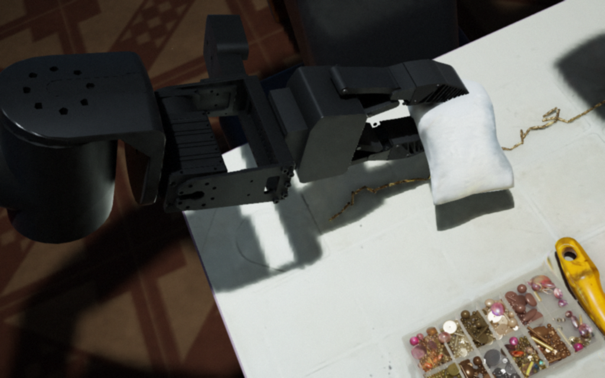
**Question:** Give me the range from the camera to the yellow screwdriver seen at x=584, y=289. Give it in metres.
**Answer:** 0.630 meters

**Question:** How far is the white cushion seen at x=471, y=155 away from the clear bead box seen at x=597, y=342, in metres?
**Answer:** 0.177 meters

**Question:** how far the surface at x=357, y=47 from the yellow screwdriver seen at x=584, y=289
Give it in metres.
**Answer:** 0.372 meters

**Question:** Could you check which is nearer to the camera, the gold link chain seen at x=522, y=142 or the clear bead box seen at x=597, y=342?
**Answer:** the clear bead box

